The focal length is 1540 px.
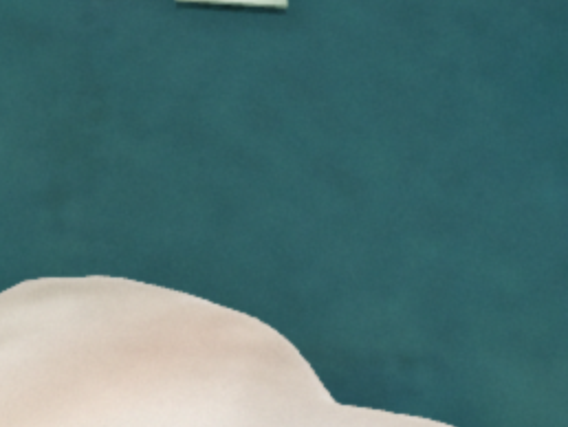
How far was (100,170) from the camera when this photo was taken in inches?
9.62

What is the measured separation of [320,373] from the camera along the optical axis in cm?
22.9

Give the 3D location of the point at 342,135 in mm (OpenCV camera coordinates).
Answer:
(10, -13, 255)

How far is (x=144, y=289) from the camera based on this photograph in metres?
0.183

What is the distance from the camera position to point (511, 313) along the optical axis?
24.0 centimetres

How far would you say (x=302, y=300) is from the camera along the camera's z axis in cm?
23.6

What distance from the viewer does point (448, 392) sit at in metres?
0.230

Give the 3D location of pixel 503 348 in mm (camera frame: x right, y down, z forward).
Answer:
(33, 21, 236)

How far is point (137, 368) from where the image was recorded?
0.166 m

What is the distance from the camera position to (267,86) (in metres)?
0.259

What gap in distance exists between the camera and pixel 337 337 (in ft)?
0.763

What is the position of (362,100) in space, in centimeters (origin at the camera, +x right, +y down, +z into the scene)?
(1.3, -1.9, 26.0)
